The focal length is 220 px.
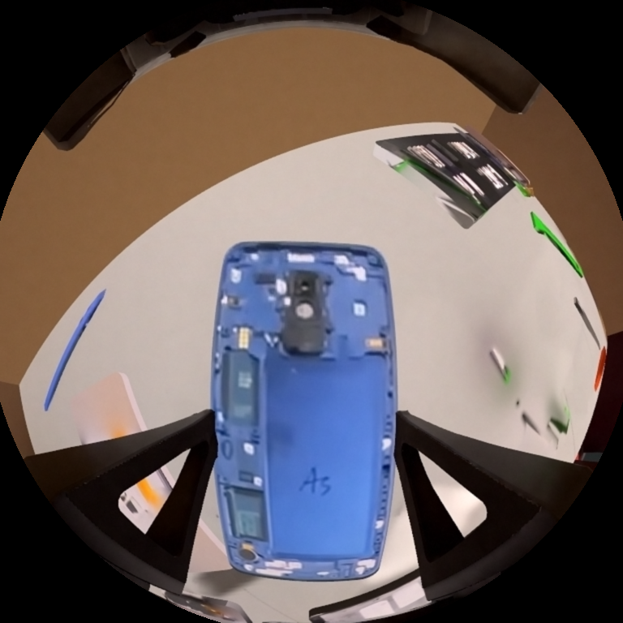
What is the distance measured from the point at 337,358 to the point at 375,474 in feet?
0.17

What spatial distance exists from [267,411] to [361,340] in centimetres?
4.7

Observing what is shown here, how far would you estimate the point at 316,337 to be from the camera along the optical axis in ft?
0.29

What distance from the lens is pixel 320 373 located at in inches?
3.34

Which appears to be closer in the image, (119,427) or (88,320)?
(119,427)

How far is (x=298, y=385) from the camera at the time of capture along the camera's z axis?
83mm

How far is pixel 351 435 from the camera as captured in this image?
77 millimetres

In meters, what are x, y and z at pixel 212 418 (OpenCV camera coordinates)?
(-0.039, 0.042, 0.076)

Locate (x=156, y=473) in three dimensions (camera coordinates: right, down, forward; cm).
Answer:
(-9.0, 9.4, 8.3)

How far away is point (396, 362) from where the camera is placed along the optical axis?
0.09 metres

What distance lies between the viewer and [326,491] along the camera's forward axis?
69 mm

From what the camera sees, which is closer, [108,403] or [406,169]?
[108,403]

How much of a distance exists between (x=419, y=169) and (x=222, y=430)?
21.7cm

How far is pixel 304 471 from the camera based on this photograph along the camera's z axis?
0.238 feet

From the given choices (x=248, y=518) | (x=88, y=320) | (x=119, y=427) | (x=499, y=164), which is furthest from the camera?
(x=499, y=164)

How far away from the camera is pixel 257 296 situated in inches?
3.72

